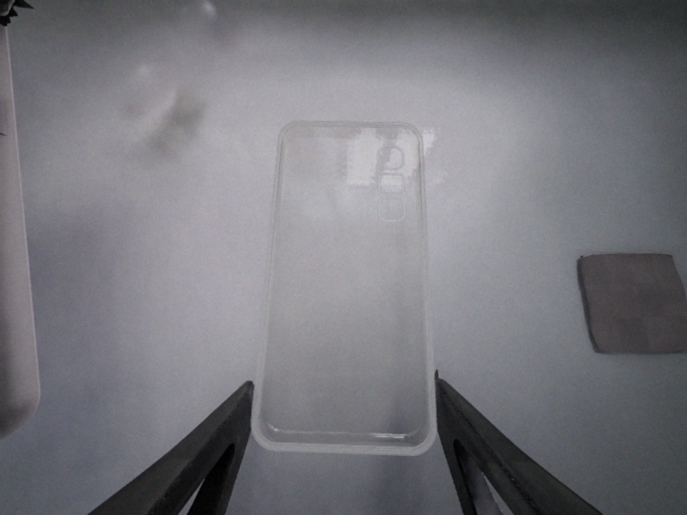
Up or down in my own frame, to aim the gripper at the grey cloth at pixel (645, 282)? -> up
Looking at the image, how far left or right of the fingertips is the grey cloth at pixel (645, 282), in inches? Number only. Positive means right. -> 7.5
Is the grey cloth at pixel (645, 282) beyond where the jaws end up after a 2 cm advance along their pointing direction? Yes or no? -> yes
